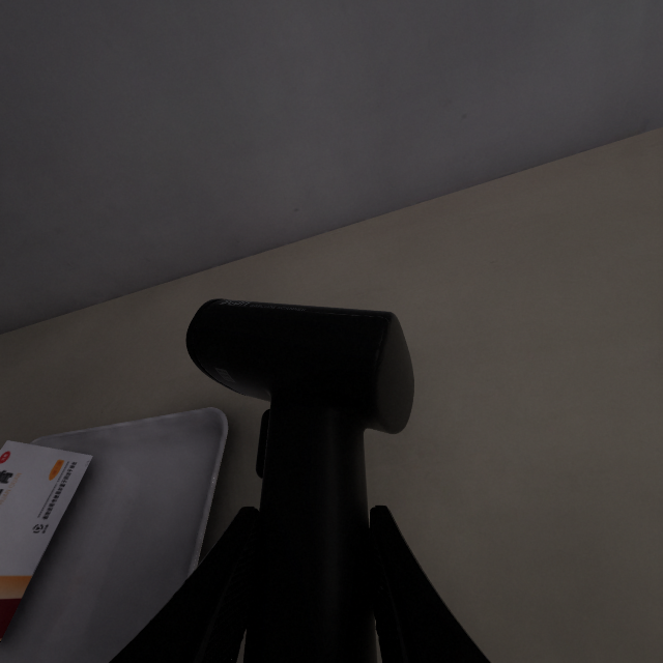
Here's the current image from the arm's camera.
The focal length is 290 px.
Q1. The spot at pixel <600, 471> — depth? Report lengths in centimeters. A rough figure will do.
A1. Its depth is about 16 cm.

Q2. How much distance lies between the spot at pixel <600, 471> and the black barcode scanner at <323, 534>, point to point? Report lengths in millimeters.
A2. I get 166 mm.

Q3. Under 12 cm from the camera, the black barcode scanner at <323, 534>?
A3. Yes

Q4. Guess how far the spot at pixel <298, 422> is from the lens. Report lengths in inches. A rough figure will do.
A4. Roughly 4 in from the viewpoint.

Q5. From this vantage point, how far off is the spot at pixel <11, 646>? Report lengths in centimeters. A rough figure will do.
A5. That's 20 cm.

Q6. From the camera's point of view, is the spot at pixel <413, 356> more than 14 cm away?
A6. Yes

